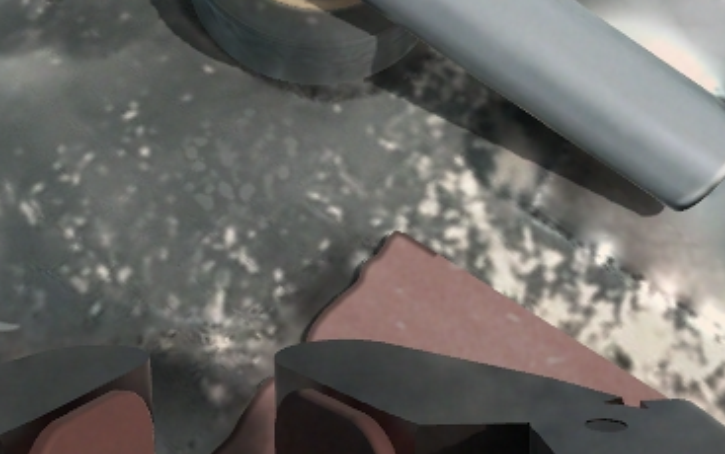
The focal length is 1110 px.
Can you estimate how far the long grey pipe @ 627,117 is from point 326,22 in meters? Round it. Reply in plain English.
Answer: The direct distance between point 326,22 and the long grey pipe @ 627,117 works out to 0.07 metres.
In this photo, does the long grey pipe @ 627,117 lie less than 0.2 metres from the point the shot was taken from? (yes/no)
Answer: No.
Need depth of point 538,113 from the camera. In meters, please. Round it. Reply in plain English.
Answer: The camera depth at point 538,113 is 0.25 metres.
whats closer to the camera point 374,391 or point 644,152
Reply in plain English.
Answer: Comparing point 374,391 and point 644,152, the smaller distance from the camera belongs to point 374,391.
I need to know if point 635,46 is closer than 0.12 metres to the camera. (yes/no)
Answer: No.
